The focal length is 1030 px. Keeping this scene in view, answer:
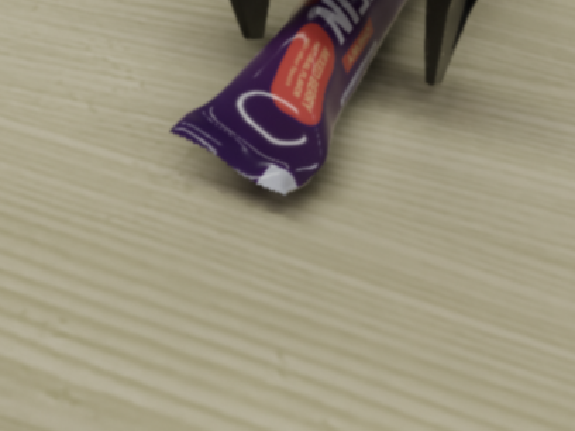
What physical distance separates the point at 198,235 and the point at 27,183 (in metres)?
0.06

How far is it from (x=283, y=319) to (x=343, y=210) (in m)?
0.04

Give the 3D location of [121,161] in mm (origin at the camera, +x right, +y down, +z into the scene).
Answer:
(-56, -18, 358)

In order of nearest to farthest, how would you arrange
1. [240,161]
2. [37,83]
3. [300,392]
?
[300,392]
[240,161]
[37,83]

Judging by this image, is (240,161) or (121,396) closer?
(121,396)

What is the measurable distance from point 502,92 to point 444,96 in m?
0.02

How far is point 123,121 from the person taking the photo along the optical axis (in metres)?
0.37

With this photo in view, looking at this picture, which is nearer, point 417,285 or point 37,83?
point 417,285

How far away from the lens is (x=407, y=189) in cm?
34.1

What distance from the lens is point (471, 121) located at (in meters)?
0.36

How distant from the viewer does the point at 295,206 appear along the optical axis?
340 mm

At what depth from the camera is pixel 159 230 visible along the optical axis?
339 millimetres

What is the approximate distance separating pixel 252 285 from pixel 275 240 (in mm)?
18

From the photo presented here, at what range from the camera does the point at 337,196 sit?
342 mm

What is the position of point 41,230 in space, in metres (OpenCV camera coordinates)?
(-0.079, 0.005, 0.342)

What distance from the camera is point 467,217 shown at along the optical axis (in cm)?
33.2

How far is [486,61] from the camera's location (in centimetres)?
37.4
